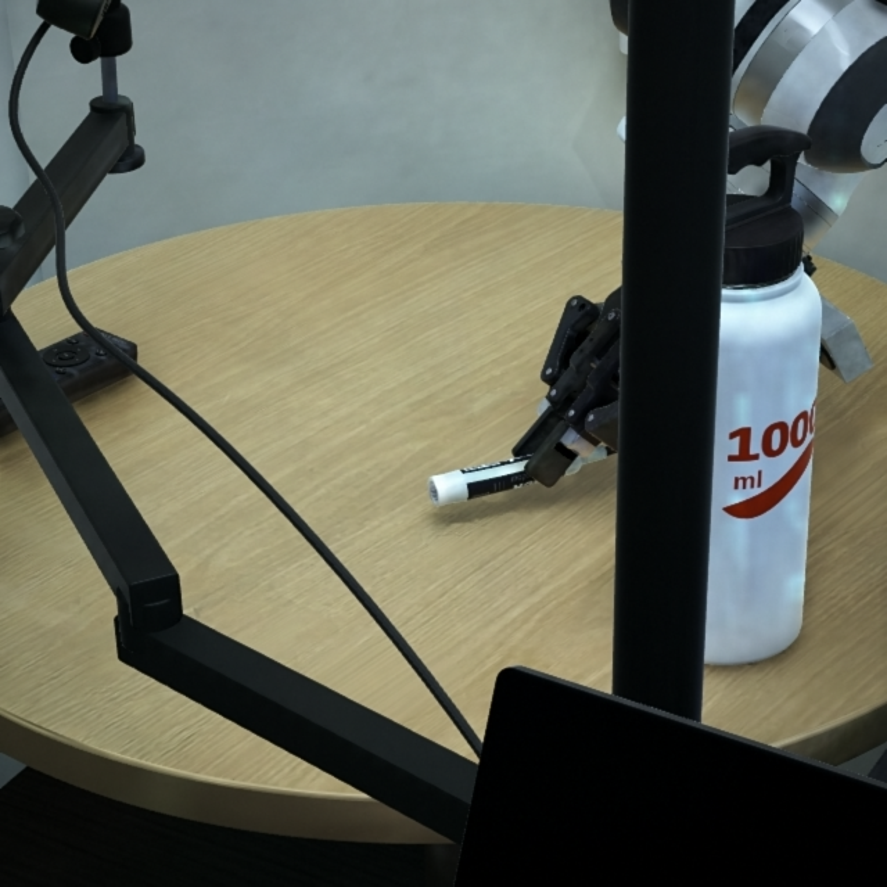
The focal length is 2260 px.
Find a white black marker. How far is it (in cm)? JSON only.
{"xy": [502, 474], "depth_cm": 133.0}
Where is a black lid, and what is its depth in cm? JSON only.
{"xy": [764, 258], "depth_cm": 110.2}
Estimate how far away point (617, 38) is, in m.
1.729
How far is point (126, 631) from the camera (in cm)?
86.9
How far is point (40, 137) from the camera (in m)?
2.062
